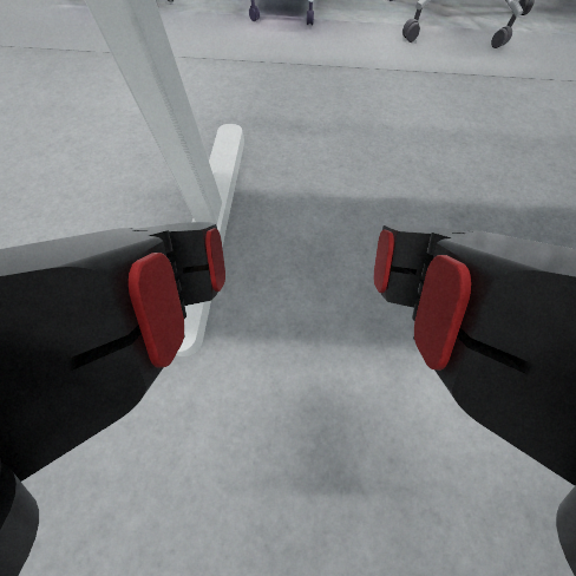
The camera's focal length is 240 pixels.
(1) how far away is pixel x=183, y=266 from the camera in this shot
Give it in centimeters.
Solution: 12.8 centimetres.
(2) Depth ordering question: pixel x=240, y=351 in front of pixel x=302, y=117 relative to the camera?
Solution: Yep.
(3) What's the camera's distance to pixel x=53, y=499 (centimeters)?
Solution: 36.2 centimetres.
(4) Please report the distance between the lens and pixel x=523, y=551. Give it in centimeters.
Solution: 30.0 centimetres.
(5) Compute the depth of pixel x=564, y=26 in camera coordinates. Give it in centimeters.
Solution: 117.2 centimetres.
